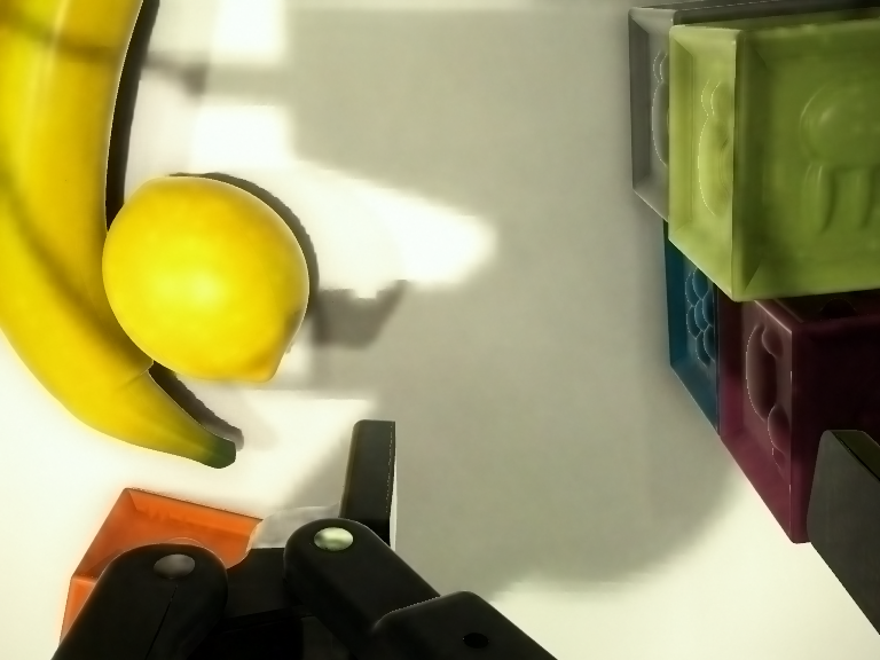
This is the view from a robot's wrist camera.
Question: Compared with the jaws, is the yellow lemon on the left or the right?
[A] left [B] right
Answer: A

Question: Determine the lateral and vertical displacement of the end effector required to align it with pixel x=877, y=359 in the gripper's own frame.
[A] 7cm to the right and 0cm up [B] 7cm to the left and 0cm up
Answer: A

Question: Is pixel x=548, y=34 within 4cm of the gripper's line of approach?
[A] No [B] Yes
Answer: A

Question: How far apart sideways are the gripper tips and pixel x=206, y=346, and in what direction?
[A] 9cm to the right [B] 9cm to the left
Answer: B

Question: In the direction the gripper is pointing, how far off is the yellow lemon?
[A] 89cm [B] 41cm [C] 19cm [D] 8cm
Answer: D

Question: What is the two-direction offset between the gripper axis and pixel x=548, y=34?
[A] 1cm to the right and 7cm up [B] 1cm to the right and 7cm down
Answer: A

